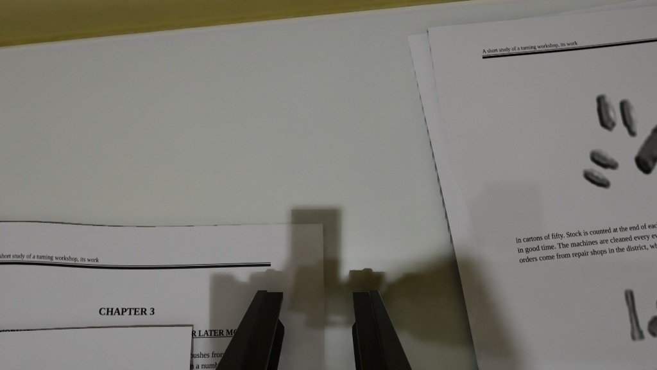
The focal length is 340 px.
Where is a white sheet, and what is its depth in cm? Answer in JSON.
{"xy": [462, 245], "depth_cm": 18.5}
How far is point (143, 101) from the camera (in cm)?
20.1
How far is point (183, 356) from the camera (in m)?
0.176
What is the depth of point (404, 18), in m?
0.208
